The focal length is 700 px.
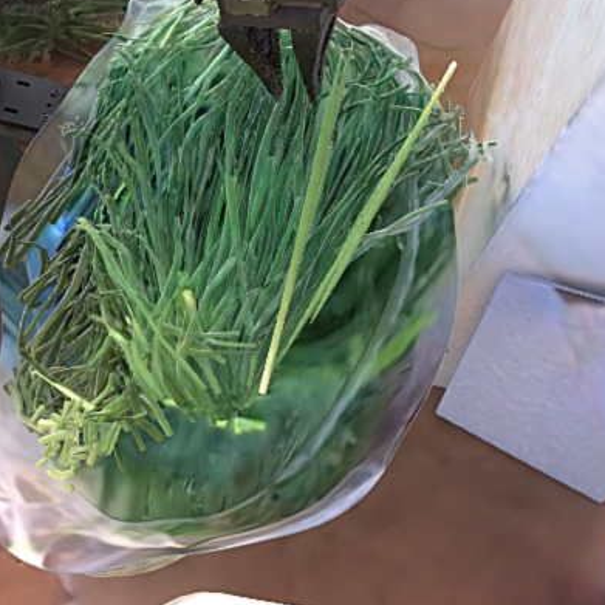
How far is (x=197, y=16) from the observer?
2.301ft

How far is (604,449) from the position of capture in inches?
38.80

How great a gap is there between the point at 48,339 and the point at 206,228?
175mm

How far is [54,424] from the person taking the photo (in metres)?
0.488

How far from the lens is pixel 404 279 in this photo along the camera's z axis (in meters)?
0.688

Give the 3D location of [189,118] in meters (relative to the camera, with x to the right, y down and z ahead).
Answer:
(-0.099, -0.163, 0.662)

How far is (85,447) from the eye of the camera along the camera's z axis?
54.2cm

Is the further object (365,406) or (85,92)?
(85,92)

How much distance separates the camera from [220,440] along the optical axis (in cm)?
62.3

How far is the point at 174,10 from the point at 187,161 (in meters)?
0.157

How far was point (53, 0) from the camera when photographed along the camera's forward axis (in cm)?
135.4

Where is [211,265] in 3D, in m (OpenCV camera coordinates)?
(-0.077, -0.030, 0.627)

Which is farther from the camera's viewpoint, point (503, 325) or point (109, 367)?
point (503, 325)

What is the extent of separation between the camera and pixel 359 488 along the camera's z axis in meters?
0.564

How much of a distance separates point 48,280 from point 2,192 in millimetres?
394

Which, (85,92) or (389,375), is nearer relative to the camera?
(389,375)

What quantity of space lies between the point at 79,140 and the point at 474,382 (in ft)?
1.957
